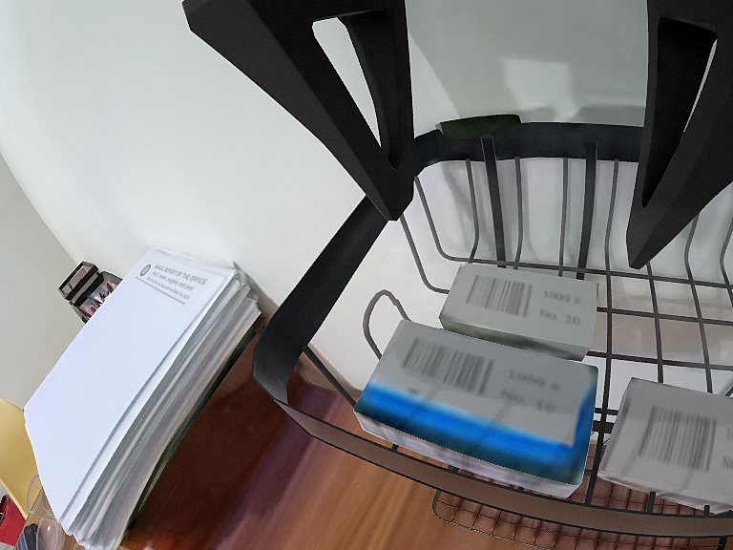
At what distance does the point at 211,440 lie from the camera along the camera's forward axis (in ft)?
1.010

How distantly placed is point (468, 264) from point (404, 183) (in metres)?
0.050

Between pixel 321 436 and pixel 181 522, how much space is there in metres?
0.377

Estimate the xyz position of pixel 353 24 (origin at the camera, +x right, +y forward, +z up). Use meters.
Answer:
(-0.004, 0.080, 0.075)

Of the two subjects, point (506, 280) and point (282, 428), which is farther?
point (282, 428)

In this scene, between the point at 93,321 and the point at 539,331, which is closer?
the point at 539,331

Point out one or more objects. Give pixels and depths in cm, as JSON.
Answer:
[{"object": "small box", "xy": [534, 425], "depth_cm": 7.4}, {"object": "black wire organizer", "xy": [582, 139], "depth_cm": 10.2}]

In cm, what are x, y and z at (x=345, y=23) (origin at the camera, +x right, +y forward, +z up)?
(-0.7, 8.1, 7.6)

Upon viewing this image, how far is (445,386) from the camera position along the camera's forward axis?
92mm

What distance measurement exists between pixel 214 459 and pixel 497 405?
35.3 centimetres

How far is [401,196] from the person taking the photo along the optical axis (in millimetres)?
96

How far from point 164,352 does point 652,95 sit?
0.370m

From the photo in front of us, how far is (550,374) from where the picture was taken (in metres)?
0.083

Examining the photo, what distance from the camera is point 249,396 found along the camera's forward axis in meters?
0.353

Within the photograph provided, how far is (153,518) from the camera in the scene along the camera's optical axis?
0.236 metres

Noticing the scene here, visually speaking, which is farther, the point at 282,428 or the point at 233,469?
the point at 282,428

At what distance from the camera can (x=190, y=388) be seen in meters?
0.277

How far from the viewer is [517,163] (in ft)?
0.392
